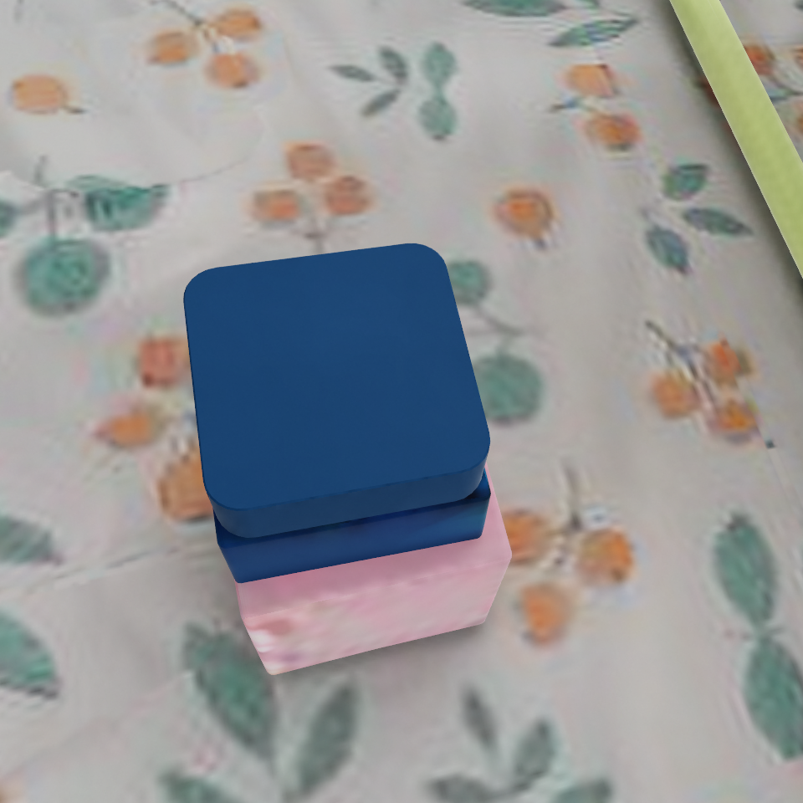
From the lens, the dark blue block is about 210 millimetres away.
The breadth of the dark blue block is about 62 millimetres.
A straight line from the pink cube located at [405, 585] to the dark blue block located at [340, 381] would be 61 millimetres long.
